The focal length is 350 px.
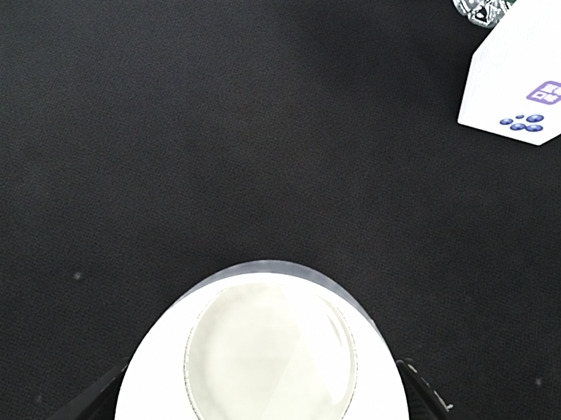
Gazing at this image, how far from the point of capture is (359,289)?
20.5 cm

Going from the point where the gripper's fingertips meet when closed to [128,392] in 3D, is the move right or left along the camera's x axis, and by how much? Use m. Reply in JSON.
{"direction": "left", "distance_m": 0.036}

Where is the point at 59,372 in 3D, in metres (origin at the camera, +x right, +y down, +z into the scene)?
(-0.125, 0.092, 0.195)

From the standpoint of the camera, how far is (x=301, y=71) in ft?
0.772

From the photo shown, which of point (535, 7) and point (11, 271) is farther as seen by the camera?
point (11, 271)

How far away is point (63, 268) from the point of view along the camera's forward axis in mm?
207

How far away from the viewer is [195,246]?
210 millimetres

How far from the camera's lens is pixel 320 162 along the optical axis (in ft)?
0.726

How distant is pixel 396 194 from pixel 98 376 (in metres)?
0.205

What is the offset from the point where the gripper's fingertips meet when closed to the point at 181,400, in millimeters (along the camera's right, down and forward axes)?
(-39, 24, 29)

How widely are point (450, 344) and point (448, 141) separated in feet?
0.410

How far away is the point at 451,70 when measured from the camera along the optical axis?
23.5 cm

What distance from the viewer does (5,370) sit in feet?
0.641

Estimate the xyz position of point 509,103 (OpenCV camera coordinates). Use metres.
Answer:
(0.128, -0.060, 0.194)

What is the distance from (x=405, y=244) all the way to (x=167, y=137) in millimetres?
165

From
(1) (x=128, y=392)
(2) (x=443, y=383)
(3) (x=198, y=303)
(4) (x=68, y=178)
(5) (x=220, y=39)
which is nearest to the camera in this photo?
(1) (x=128, y=392)

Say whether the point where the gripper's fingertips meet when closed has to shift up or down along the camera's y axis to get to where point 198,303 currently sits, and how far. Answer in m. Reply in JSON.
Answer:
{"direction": "up", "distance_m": 0.019}

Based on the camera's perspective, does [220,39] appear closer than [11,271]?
No

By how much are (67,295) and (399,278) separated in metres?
0.197

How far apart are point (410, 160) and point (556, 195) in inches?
3.63

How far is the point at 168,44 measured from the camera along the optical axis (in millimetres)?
240

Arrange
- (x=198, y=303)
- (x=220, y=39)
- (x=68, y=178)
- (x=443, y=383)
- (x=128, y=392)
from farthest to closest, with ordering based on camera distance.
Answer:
(x=220, y=39), (x=68, y=178), (x=443, y=383), (x=198, y=303), (x=128, y=392)

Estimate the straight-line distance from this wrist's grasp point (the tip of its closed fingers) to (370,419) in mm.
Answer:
46

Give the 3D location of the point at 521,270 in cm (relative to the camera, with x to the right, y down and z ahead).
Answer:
(14.4, 3.6, 20.7)

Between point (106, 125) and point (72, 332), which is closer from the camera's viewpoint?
point (72, 332)

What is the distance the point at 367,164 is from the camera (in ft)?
0.725

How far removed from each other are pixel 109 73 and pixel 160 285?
0.487ft
